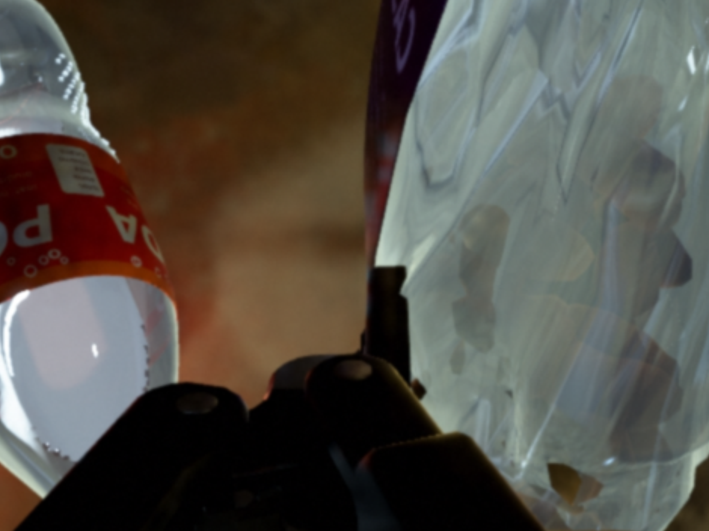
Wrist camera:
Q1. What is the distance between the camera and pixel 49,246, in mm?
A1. 277 mm, roughly.

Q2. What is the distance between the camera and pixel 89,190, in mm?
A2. 297 mm, roughly.

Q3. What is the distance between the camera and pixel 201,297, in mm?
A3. 353 mm, roughly.

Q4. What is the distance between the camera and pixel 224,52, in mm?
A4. 424 mm, roughly.

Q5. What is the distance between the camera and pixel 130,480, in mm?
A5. 102 mm, roughly.

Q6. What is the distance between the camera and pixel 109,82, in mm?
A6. 415 mm, roughly.

